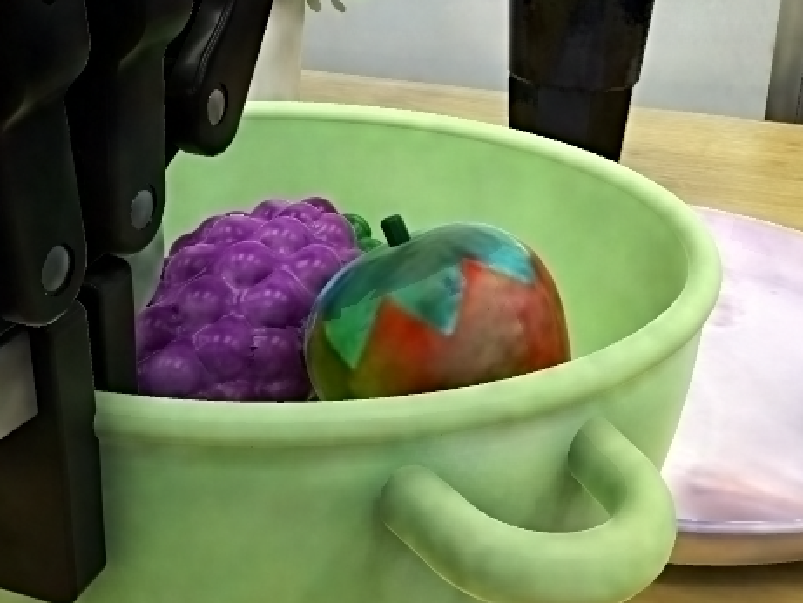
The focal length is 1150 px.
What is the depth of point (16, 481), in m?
0.131
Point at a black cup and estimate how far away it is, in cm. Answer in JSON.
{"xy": [561, 4], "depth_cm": 51.4}
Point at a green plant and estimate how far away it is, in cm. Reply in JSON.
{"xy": [274, 74], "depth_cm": 60.3}
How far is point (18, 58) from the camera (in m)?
0.102
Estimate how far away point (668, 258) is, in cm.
21.7
